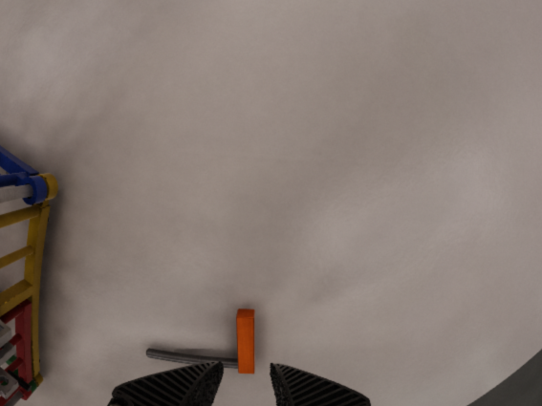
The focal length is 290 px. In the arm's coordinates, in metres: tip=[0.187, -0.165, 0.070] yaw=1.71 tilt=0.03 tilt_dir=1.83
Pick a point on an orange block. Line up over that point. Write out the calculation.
Orange block: pixel (243, 352)
Going straight down, the gripper lands at: (247, 337)
Gap right in the image ≈ -0.003 m
Gap up in the image ≈ -0.011 m
Image right, in the arm's axes = (cos(yaw), sin(yaw)) = (cos(1.71), sin(1.71)) = (-0.139, 0.990)
Image up, in the arm's axes = (-sin(yaw), cos(yaw)) = (-0.990, -0.139)
Move = gap right × image right + gap up × image up = -0.003 × (-0.139, 0.990) + (-0.011) × (-0.990, -0.139) = (0.011, -0.001) m
Goal = tip + move = (0.187, -0.165) + (0.011, -0.001) = (0.198, -0.166) m
Length of the move = √(0.011² + (-0.001)²) = 0.011 m
Already lined up (within 0.02 m)? 0.011 < 0.02, so yes
